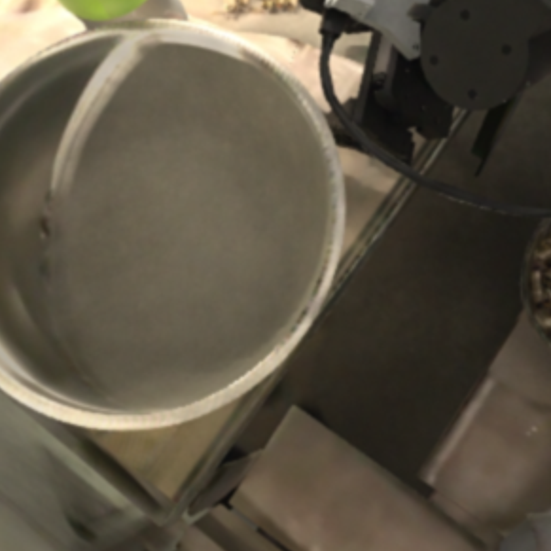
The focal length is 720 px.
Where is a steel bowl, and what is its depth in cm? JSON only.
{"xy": [190, 233], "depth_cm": 54.9}
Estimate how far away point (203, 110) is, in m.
0.541
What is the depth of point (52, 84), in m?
0.495
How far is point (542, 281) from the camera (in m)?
0.726
